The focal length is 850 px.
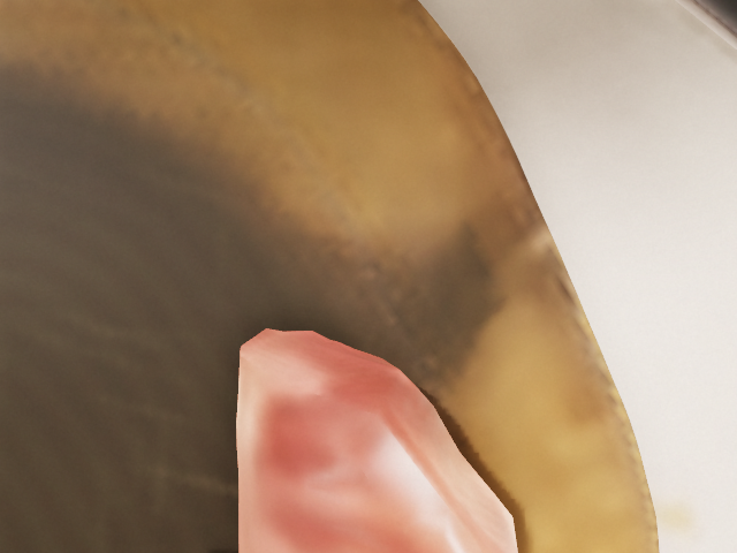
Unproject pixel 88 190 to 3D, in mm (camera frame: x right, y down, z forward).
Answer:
(-35, -11, 105)

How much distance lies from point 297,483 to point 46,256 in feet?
0.157

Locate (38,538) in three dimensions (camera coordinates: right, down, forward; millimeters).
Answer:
(-43, 34, 111)

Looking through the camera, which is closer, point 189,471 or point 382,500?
point 382,500

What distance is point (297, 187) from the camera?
0.110 metres

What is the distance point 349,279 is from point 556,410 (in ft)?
0.119

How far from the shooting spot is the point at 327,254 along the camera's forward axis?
4.42 inches

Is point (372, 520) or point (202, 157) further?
point (202, 157)

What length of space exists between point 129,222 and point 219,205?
0.011 meters

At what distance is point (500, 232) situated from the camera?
0.116 metres

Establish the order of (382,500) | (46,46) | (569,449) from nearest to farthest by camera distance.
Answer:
(382,500), (46,46), (569,449)

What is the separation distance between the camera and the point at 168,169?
10.7 cm

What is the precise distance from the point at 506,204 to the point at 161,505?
0.202 ft

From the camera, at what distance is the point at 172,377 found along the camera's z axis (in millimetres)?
111

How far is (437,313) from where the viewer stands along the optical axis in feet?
0.382

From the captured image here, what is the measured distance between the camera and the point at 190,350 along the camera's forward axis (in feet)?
0.364

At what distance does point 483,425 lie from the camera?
0.120m

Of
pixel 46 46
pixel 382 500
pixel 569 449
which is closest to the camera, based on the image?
pixel 382 500

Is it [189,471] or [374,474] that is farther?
[189,471]

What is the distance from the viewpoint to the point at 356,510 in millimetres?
76

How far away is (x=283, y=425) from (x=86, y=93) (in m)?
0.050

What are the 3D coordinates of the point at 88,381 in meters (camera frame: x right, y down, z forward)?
(-0.036, 0.014, 0.109)
